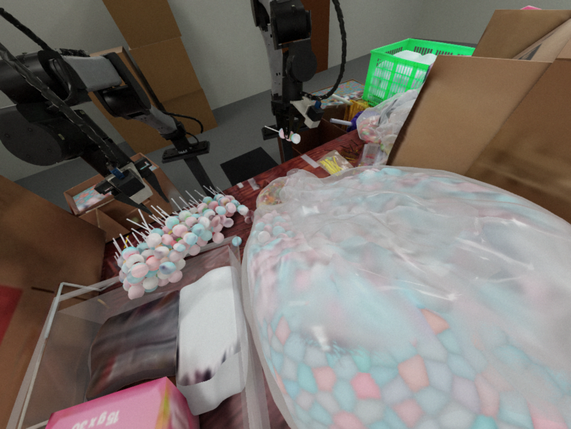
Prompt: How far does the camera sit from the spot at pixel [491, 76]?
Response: 302 mm

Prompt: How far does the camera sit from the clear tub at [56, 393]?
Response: 294 mm

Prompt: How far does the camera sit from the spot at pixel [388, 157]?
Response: 502 mm

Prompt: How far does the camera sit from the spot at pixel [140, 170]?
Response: 392 mm

